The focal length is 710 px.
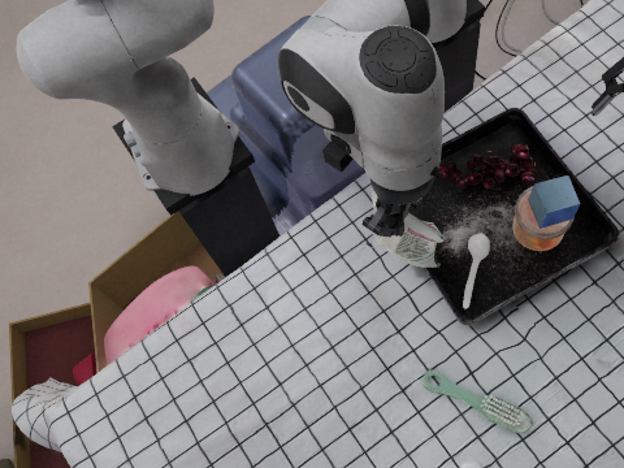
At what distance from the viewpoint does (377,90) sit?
62.6 centimetres

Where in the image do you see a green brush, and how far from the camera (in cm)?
(498,406), 99.4 cm

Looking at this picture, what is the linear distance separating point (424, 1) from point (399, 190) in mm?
196

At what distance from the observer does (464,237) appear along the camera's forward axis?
111.5cm

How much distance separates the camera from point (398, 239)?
0.954 meters

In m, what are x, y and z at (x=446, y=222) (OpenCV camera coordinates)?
(0.216, -0.018, 1.129)

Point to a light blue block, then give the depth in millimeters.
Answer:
(546,202), 993 millimeters

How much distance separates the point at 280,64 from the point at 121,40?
269 mm

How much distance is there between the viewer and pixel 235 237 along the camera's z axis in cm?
137.5

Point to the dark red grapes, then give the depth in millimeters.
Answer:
(521,151), 1112 millimeters

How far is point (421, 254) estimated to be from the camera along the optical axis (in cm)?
98.2

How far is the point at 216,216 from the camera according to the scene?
1.276m

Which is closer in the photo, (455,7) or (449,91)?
(455,7)

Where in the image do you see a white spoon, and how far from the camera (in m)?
[479,251], 1.089 m

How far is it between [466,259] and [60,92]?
62.7 centimetres

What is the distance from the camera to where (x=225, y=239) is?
1360 mm

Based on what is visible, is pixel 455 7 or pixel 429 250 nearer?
pixel 429 250

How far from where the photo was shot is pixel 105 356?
5.091 feet

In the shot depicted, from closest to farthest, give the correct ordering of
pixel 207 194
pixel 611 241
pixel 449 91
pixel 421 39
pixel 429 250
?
pixel 421 39 < pixel 429 250 < pixel 611 241 < pixel 207 194 < pixel 449 91

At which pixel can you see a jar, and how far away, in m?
[527,241], 1.068 m

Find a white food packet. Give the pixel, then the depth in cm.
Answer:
(403,246), 96.1 cm

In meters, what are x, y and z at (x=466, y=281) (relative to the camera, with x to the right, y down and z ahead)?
(0.237, 0.073, 1.083)

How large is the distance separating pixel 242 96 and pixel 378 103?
709mm
